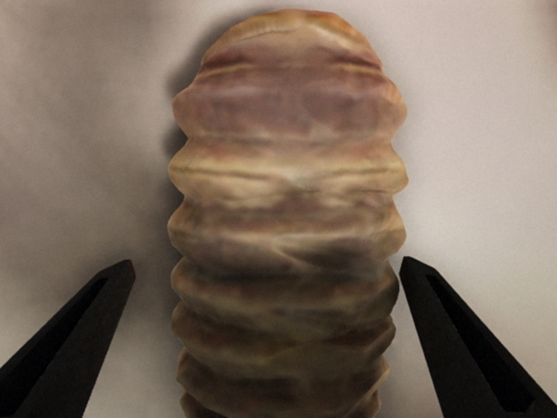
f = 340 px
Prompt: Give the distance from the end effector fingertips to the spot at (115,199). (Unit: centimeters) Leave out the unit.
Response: 6.5

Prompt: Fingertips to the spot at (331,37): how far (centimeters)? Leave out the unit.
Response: 7.3

